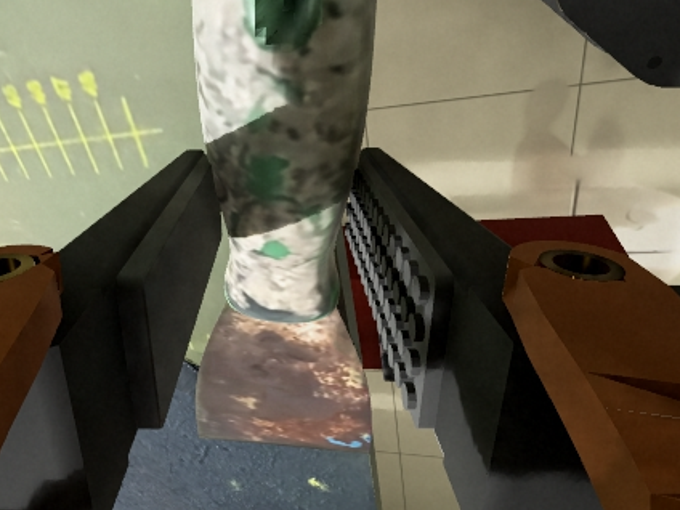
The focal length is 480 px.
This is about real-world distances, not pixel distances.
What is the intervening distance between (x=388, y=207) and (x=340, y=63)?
25 millimetres

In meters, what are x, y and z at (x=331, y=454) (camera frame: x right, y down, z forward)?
(-0.006, 0.093, 0.232)

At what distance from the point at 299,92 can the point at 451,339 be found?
0.048 meters

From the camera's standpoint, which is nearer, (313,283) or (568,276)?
(568,276)

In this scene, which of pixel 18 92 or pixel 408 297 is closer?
pixel 408 297

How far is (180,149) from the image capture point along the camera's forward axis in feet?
0.484

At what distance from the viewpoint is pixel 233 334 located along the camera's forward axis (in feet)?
0.480

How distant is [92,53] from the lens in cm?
13.2

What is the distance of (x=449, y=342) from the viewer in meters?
0.053

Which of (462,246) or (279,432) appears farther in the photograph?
(279,432)

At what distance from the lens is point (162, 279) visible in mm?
55

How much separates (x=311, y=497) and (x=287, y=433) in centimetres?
8.3

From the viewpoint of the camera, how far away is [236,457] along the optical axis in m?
0.246

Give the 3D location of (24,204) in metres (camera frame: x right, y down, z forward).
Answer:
(-0.120, -0.019, 0.168)

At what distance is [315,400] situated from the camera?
174 mm

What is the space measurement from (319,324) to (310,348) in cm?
1.3

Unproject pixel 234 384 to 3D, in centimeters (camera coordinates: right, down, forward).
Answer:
(-3.8, 4.5, 16.8)

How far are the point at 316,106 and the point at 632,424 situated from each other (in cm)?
6.7

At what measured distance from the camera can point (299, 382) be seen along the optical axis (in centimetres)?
16.6

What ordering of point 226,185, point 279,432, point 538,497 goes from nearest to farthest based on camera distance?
point 538,497 → point 226,185 → point 279,432

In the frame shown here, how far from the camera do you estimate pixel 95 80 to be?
0.137 metres

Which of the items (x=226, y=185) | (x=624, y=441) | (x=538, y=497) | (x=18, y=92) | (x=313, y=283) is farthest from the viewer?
(x=18, y=92)

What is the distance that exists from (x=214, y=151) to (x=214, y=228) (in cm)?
1.7
